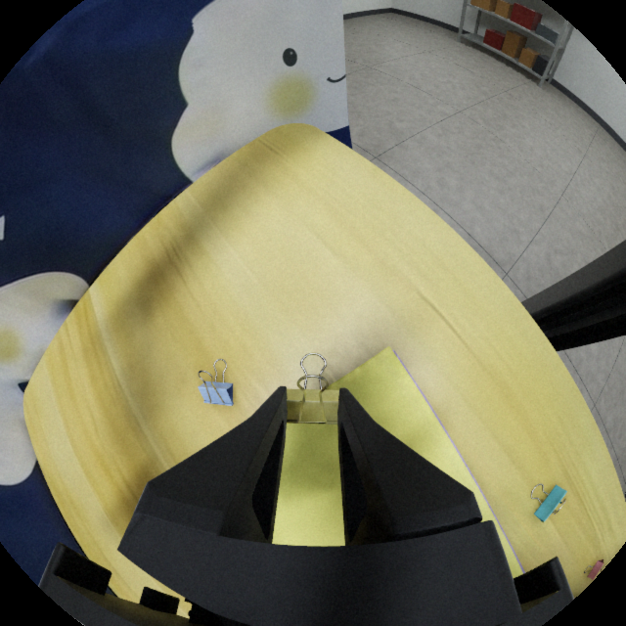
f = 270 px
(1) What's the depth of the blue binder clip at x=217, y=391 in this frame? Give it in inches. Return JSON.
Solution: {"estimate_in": 7.1}
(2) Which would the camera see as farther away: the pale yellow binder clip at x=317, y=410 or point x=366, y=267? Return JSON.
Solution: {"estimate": "point x=366, y=267"}
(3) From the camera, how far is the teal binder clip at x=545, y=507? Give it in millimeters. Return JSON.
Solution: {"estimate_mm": 122}
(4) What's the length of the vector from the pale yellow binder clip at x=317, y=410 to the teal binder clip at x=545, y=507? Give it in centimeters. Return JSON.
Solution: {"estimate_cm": 23.2}
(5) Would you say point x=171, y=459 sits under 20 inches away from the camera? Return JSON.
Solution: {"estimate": true}
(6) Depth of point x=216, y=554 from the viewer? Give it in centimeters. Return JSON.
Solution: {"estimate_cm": 2.9}
